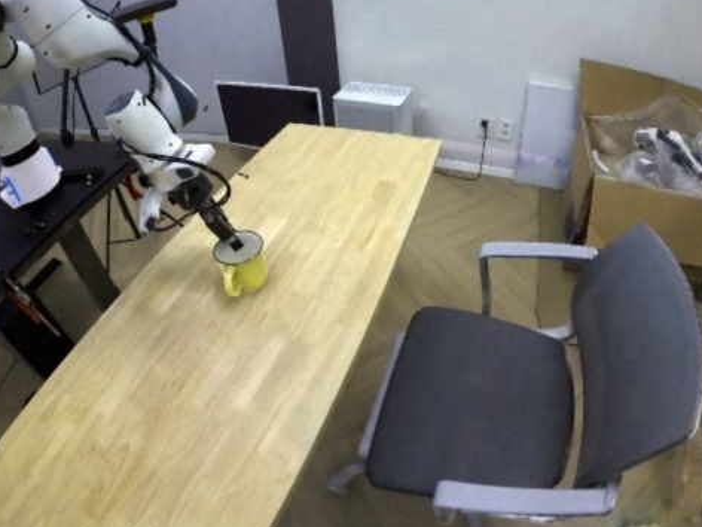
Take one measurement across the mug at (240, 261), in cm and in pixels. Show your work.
Real span ≈ 8.1 cm
Endpoints: (221, 268), (263, 254)
Span in pixels = √((263 - 221)² + (268 - 254)²) = 44 px
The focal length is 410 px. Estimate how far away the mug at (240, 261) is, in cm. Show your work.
Distance from the camera = focal length · real span / span in pixels = 410 · 8.1 / 44 = 75.5 cm
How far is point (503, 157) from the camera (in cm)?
211.0
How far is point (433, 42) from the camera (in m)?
1.881
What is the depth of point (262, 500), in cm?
47.2
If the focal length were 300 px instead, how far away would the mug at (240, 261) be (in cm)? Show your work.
Distance from the camera = focal length · real span / span in pixels = 300 · 8.1 / 44 = 55.2 cm
